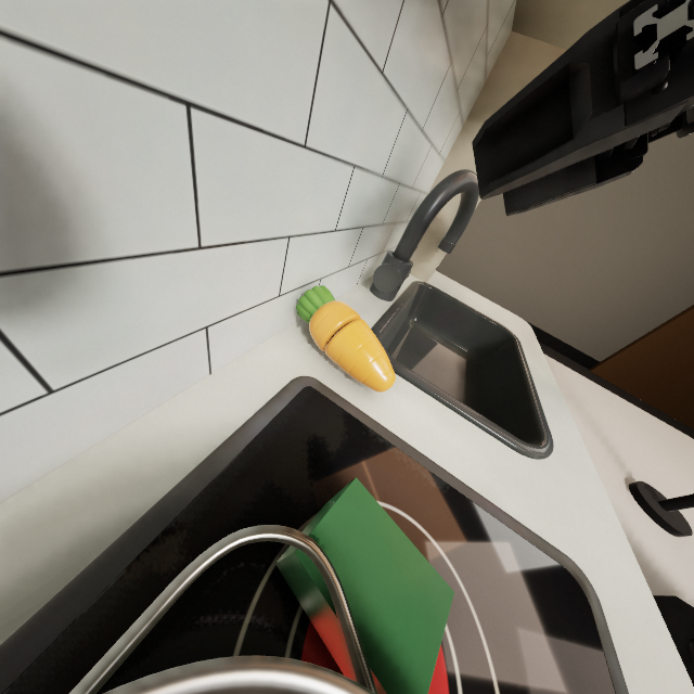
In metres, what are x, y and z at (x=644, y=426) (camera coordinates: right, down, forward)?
(0.737, 0.197, 0.546)

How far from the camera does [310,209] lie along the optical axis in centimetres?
11.9

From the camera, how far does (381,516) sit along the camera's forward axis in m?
0.068

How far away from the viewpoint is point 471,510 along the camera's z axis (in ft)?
0.387

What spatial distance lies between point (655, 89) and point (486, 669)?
0.181 meters

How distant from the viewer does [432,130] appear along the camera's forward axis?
0.654ft

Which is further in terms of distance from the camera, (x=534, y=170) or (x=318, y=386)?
(x=318, y=386)

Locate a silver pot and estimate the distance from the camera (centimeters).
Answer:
(322, 680), 3.5 centimeters

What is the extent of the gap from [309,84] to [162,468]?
15.7cm

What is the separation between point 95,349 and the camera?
0.069m

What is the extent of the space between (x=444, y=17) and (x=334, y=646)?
0.282 meters

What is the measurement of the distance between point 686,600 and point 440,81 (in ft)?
1.950

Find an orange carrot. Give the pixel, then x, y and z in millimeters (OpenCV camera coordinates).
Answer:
(347, 349), at (0, 2, 141)

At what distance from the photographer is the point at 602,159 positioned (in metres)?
0.102

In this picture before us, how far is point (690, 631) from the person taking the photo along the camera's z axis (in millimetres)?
209

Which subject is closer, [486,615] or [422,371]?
[486,615]

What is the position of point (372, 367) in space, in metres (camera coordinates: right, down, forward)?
(0.016, 0.013, 0.140)

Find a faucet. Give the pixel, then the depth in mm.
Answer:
(467, 183), 219 mm

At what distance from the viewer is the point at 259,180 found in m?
0.084
